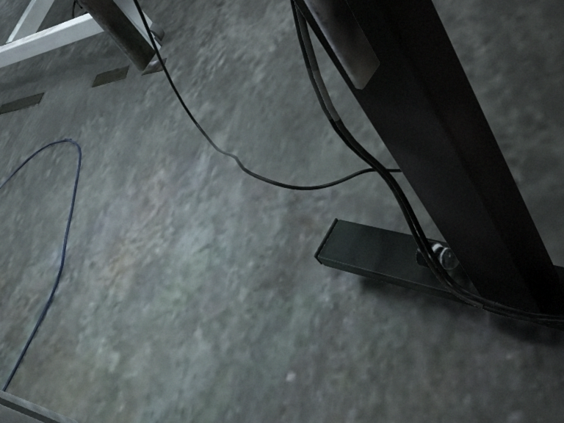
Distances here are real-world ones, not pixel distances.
the spot at (78,350) to the spot at (456,393) straight line: 0.73 metres
more distant: the spot at (78,350) or the spot at (353,292): the spot at (78,350)
the spot at (175,62) camera range: 1.73 metres
the spot at (324,352) depth value: 1.00 metres
the spot at (0,322) distance to camera: 1.47 metres
the spot at (456,393) depth (from camera): 0.87 metres
the spot at (256,130) camera depth: 1.40 metres
